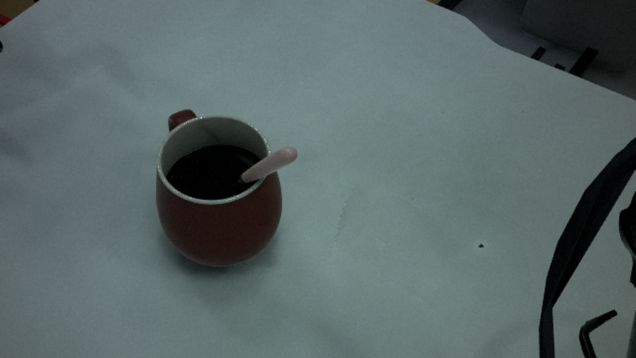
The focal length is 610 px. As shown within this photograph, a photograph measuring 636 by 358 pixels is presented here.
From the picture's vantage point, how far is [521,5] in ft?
4.020

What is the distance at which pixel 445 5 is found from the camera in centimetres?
117.7

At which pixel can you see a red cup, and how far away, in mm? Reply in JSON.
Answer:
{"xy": [198, 165], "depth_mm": 448}

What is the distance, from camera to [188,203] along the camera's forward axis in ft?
1.280

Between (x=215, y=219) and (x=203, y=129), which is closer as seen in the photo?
(x=215, y=219)

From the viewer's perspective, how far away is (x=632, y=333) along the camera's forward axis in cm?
27.8

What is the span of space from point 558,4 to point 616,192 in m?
0.925

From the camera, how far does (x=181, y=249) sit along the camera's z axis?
0.432 m

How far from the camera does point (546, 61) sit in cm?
113.0

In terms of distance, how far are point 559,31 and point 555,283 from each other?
978 millimetres

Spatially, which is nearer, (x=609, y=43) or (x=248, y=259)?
(x=248, y=259)

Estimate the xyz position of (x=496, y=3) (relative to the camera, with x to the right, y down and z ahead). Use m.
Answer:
(0.357, -0.351, 1.225)

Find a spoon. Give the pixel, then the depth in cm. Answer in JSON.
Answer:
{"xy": [276, 163], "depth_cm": 36.9}

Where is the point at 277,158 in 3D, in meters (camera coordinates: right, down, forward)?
(-0.024, -0.012, 0.366)

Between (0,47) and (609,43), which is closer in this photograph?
(0,47)

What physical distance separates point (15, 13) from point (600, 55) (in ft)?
5.078

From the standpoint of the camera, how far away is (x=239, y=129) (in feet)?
1.435

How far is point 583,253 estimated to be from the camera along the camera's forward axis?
0.918 feet

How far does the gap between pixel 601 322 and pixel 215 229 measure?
0.235m
